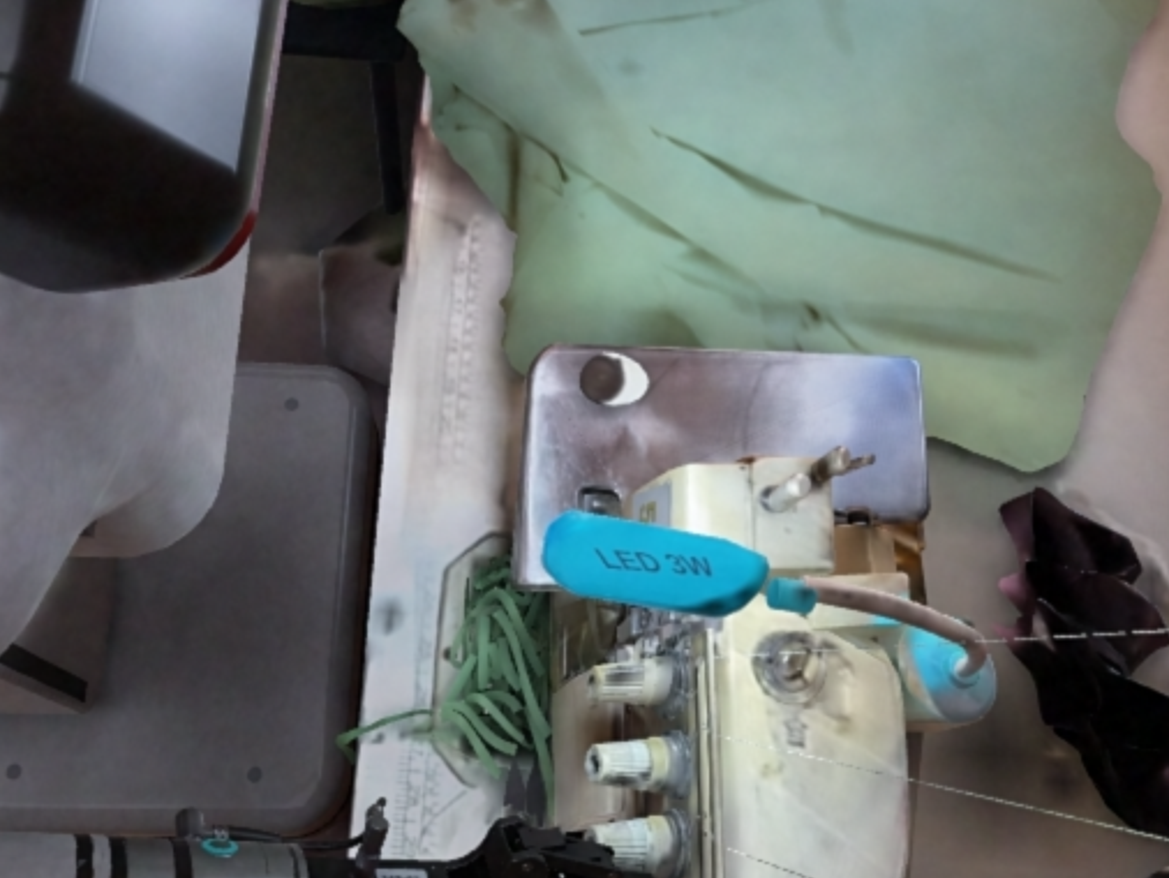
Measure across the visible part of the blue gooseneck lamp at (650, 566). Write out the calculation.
Real span ≈ 8.0 cm
Opposite edges: (542, 546), (762, 587)
Span in pixels = √((762 − 542)² + (587 − 546)²) = 224 px
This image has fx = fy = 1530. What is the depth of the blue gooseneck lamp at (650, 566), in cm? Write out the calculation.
Depth = focal length × real span / span in pixels = 1530 × 8.0 / 224 = 54.6 cm
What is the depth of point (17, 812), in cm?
119.5
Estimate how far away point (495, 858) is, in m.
0.593
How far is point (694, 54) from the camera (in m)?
0.982
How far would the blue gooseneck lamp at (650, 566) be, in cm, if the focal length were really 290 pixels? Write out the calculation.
Depth = focal length × real span / span in pixels = 290 × 8.0 / 224 = 10.4 cm
